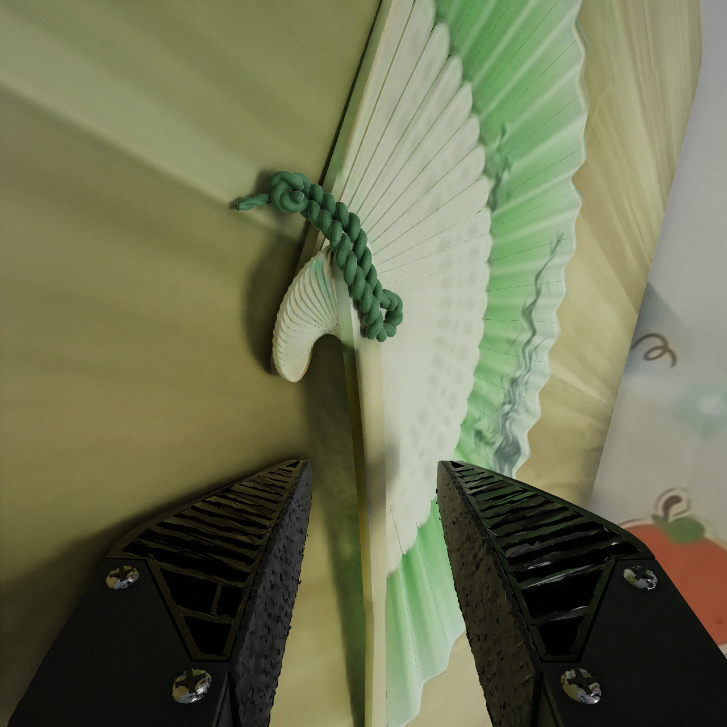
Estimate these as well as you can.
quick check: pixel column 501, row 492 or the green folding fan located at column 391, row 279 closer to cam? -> Pixel column 501, row 492
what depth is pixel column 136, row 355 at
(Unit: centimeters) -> Approximately 9.5 centimeters
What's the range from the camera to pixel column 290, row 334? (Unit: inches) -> Approximately 4.2 inches
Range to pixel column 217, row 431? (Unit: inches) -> Approximately 4.5 inches
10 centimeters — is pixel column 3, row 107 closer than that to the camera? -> Yes
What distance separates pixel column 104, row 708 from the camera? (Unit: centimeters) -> Approximately 6.4 centimeters
